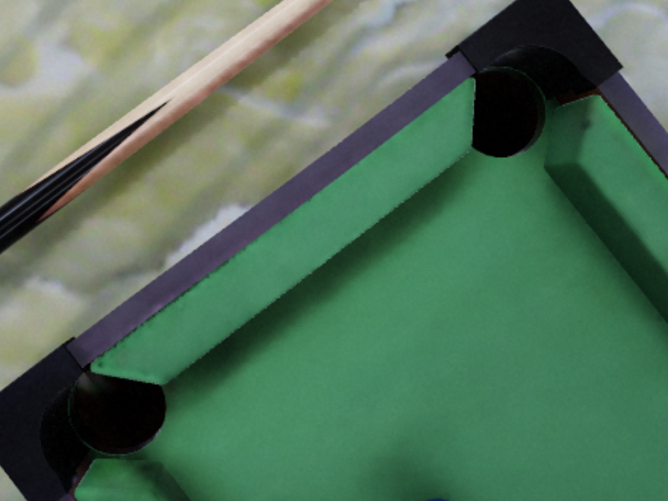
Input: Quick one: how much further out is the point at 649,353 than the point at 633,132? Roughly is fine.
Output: 3 centimeters
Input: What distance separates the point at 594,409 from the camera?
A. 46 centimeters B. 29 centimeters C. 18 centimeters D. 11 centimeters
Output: C. 18 centimeters
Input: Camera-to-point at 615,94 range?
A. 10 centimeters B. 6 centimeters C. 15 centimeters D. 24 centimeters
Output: C. 15 centimeters
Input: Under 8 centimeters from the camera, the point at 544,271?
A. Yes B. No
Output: B. No
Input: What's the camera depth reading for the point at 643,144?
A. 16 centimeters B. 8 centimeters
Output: A. 16 centimeters
